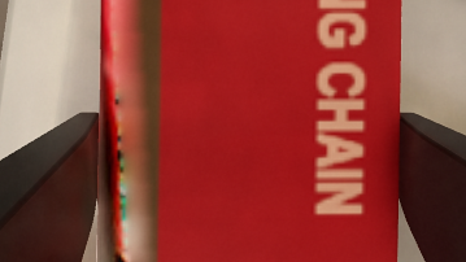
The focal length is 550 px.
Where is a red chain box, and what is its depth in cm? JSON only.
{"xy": [200, 59], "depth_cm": 10.4}
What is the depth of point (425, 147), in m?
0.094
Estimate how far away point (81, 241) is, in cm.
9.5
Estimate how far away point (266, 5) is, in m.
0.104
